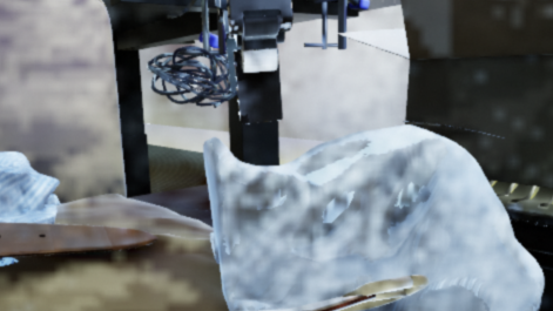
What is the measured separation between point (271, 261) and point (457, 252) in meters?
0.098

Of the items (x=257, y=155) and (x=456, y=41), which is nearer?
(x=456, y=41)

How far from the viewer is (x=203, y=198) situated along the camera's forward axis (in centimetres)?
140.6

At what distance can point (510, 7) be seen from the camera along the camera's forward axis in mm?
432

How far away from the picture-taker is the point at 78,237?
302mm

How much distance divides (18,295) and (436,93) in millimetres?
453

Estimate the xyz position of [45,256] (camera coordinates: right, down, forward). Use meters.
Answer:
(-0.157, 0.069, 0.305)

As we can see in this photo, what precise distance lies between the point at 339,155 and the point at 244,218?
69 mm

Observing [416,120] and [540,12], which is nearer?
[540,12]

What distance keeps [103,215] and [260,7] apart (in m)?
0.302

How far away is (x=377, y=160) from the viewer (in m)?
0.272

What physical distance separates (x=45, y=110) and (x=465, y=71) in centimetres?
46.2

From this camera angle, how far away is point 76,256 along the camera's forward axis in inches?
12.07

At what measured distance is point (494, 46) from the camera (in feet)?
1.529

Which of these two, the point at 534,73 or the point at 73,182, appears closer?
the point at 534,73

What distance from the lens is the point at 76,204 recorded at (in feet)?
1.558

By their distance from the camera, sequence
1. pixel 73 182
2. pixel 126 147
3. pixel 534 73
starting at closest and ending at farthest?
1. pixel 534 73
2. pixel 73 182
3. pixel 126 147

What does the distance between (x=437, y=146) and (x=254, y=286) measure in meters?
0.138

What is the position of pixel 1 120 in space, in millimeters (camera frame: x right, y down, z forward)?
(-281, -36, 460)

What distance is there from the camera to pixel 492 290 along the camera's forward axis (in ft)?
0.671

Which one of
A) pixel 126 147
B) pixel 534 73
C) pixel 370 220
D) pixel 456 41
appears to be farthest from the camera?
pixel 126 147

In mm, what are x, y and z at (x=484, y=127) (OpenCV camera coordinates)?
(225, -31, 496)

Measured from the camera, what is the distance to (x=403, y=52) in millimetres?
572
